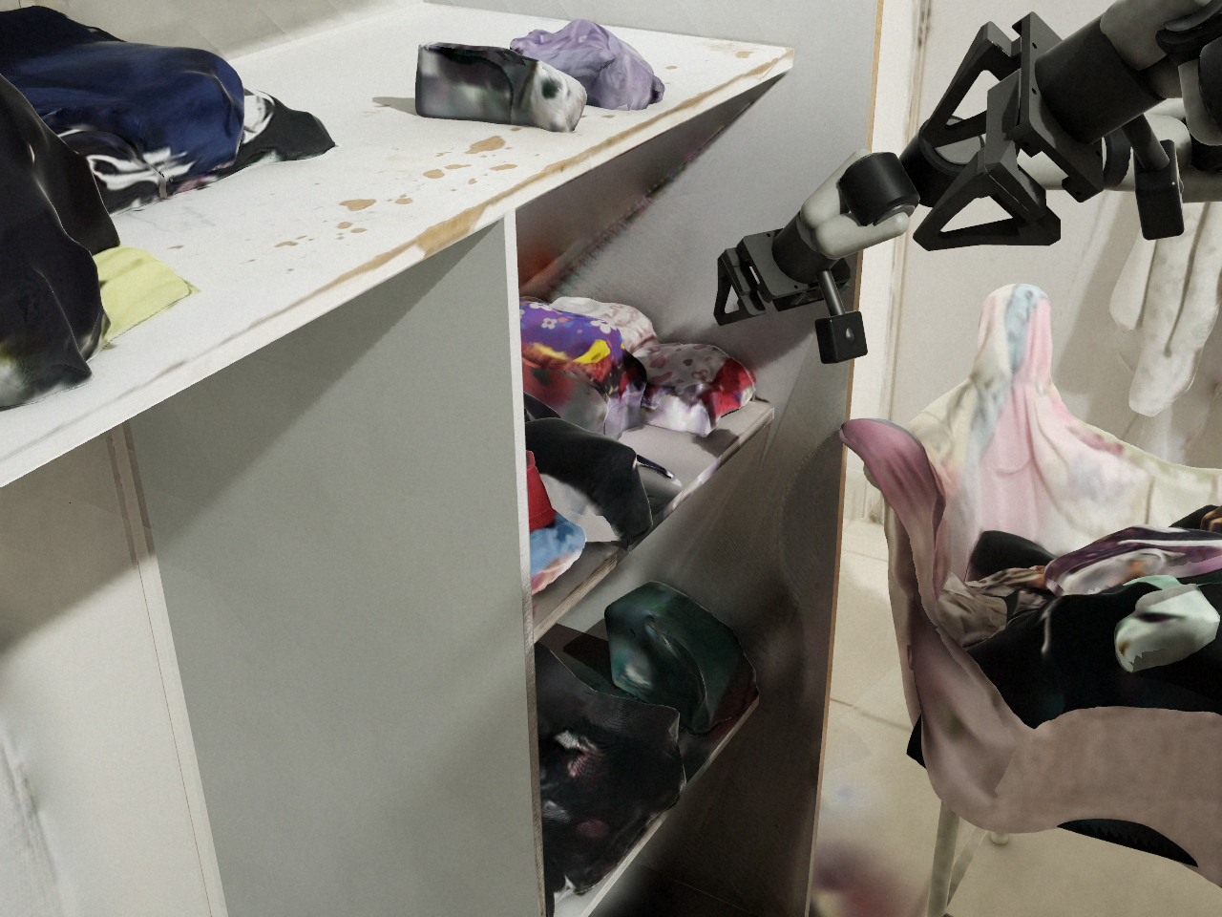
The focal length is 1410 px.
**How wide does the small grey folded garment at pixel (504, 93) measure?**
0.06 m

**Give me the direct distance from the small grey folded garment at pixel (504, 93) to the dark green garment at pixel (671, 670).**
0.80 m

**how long is the thing, the small grey folded garment at pixel (504, 93)**
0.15 m

**For this photo, is the small grey folded garment at pixel (504, 93) or the dark green garment at pixel (671, 670) closer to the camera?**
The small grey folded garment

